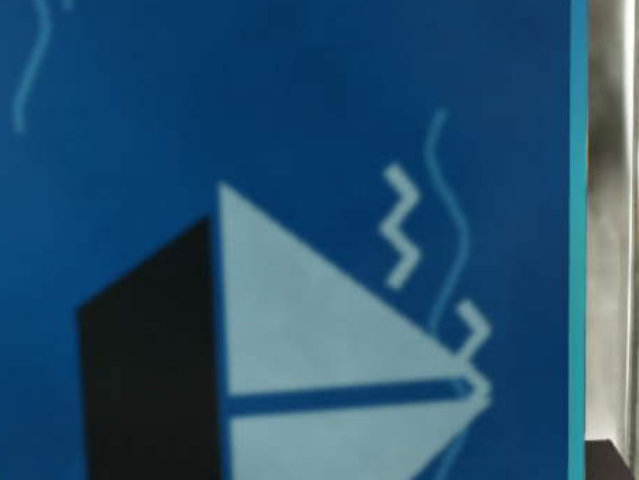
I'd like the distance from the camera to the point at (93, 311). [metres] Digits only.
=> 0.123
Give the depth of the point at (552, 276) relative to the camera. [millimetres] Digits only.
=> 124
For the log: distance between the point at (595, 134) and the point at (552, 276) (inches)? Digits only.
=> 3.0
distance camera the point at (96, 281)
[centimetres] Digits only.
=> 12.3
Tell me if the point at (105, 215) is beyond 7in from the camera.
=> No
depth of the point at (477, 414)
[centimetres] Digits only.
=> 12.7
